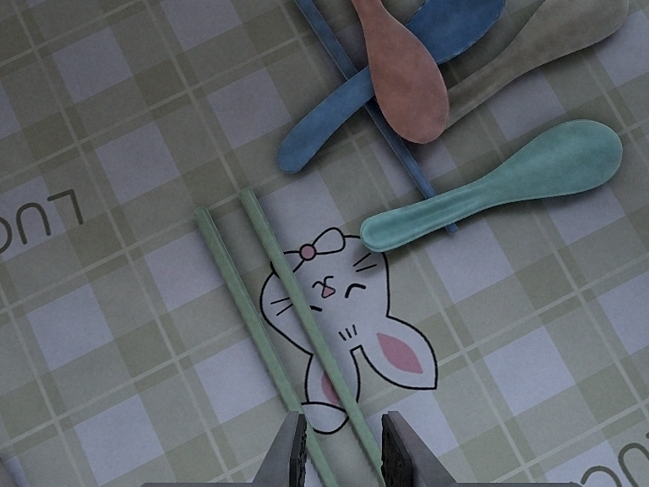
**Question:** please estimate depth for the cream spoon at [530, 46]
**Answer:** 26 centimeters

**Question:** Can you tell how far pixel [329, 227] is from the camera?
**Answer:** 26 centimeters

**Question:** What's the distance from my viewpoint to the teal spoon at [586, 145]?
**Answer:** 24 centimeters

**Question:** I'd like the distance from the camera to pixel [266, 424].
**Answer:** 25 centimeters

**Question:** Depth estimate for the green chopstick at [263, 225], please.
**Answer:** 25 centimeters

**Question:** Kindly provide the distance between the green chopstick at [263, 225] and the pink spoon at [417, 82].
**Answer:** 10 centimeters

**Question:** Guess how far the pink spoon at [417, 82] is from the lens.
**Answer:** 24 centimeters

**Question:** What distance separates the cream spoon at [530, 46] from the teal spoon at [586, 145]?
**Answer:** 6 centimeters

